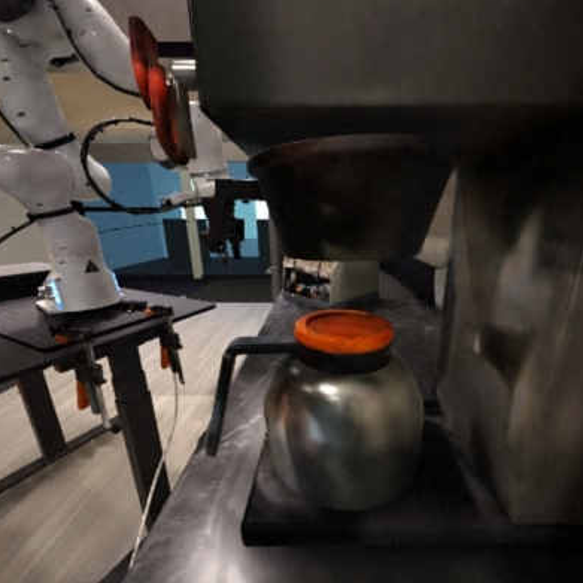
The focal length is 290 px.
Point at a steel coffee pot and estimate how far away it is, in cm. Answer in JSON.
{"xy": [328, 437], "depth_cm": 23.6}
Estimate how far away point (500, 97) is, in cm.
15.4
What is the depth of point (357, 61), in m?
0.148
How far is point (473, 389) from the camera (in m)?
0.315
